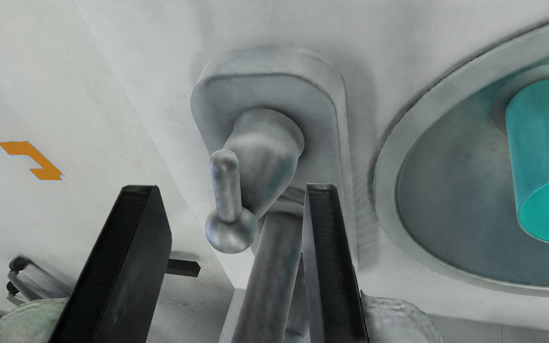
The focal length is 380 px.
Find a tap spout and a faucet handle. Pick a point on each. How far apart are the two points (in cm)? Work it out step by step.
Tap spout: at (269, 305), depth ≈ 14.3 cm
Faucet handle: at (258, 146), depth ≈ 12.6 cm
Difference in the image plane ≈ 5.9 cm
Depth difference = 14.3 − 12.6 = 1.7 cm
Total distance = √(difference in the image plane² + depth difference²) = √(5.9² + 1.7²) = 6.1 cm
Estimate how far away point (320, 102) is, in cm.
13.1
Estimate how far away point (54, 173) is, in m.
1.11
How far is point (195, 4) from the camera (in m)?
0.13
